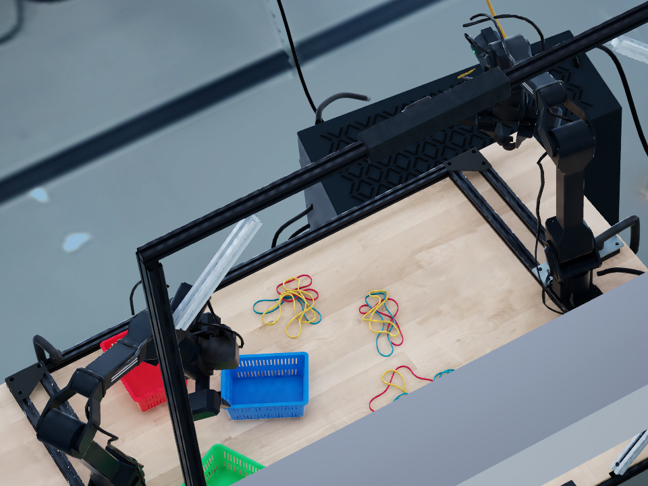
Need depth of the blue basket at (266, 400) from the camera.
4.29 m

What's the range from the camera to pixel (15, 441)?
4.28 m

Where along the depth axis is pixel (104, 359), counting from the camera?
3.86 m

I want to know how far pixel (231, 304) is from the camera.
4.44 m

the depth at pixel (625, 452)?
4.12 m

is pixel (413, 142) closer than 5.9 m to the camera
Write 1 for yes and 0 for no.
1

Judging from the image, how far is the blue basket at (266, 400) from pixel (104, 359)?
0.51 m

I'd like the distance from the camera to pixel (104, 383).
3.82 m

